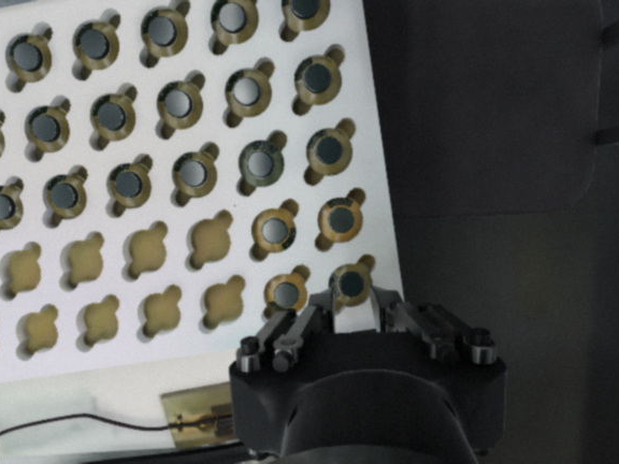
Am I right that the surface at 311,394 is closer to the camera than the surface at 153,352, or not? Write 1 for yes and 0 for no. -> 1
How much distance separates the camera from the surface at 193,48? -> Looks like 23.7 cm.
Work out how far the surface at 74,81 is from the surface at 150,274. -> Close to 13.8 cm.
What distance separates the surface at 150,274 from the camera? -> Looks like 26.0 cm.
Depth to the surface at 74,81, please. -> 24.5 cm from the camera.
